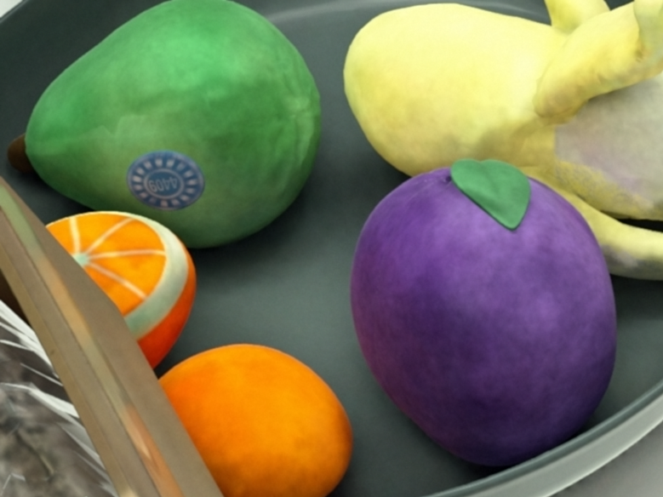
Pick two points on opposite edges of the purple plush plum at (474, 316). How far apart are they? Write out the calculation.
Physical span ≈ 6.8 cm
Opposite edges: (364, 358), (606, 267)
Span in pixels = √((606 − 364)² + (358 − 267)²) = 259 px
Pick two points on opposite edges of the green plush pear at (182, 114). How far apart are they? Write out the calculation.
Physical span ≈ 7.1 cm
Opposite edges: (77, 59), (306, 180)
Span in pixels = √((306 − 77)² + (180 − 59)²) = 259 px
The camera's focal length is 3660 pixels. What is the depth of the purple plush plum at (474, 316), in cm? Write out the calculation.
Depth = focal length × physical span ÷ span in pixels = 3660 × 6.8 ÷ 259 = 96.1 cm
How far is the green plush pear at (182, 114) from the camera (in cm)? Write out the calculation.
Depth = focal length × physical span ÷ span in pixels = 3660 × 7.1 ÷ 259 = 100.3 cm
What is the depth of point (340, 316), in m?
0.988
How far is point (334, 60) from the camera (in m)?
1.060
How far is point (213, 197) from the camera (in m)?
0.985
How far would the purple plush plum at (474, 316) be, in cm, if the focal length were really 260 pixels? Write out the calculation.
Depth = focal length × physical span ÷ span in pixels = 260 × 6.8 ÷ 259 = 6.8 cm
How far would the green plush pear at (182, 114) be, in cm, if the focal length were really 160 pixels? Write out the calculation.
Depth = focal length × physical span ÷ span in pixels = 160 × 7.1 ÷ 259 = 4.4 cm
